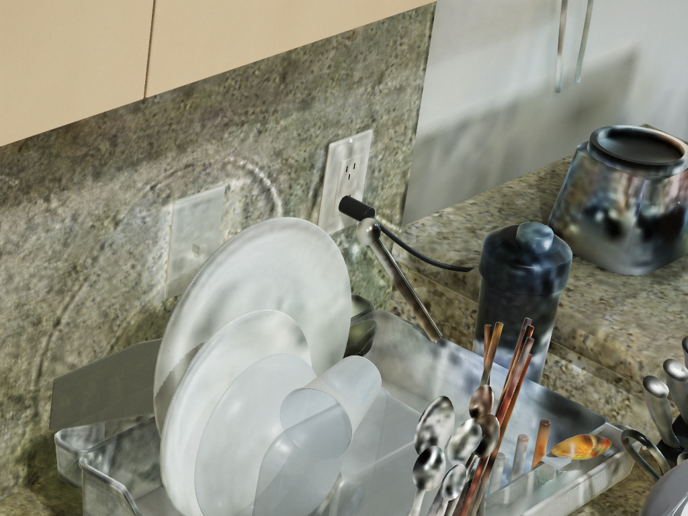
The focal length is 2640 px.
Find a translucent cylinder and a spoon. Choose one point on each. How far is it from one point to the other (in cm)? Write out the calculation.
Translucent cylinder: at (331, 386), depth ≈ 235.6 cm
Spoon: at (487, 443), depth ≈ 239.7 cm
Offset across the image ≈ 15.1 cm
Depth offset = 239.7 − 235.6 = 4.1 cm
Straight-line distance = √(offset across the image² + depth offset²) = √(15.1² + 4.1²) = 15.6 cm
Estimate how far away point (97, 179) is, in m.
2.495
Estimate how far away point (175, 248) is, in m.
2.623
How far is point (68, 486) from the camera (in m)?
2.613
